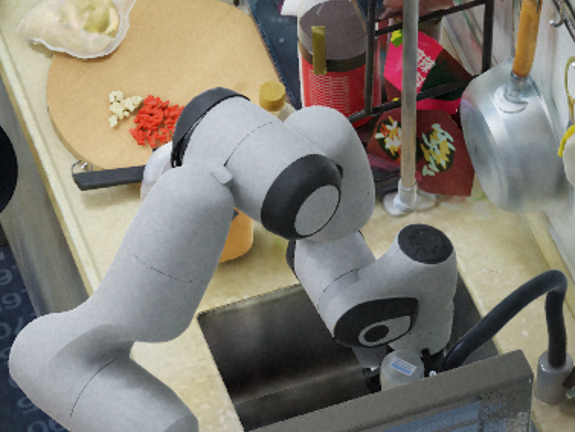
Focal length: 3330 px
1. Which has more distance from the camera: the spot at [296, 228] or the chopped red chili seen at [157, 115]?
the chopped red chili seen at [157, 115]
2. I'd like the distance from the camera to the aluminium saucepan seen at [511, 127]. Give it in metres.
4.16 m
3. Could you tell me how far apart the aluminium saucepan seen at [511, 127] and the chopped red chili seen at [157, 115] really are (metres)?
0.57 m
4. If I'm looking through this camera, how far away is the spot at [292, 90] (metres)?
4.53 m
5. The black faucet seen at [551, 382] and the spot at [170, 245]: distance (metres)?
0.70 m
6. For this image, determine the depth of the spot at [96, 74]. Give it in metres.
4.57 m
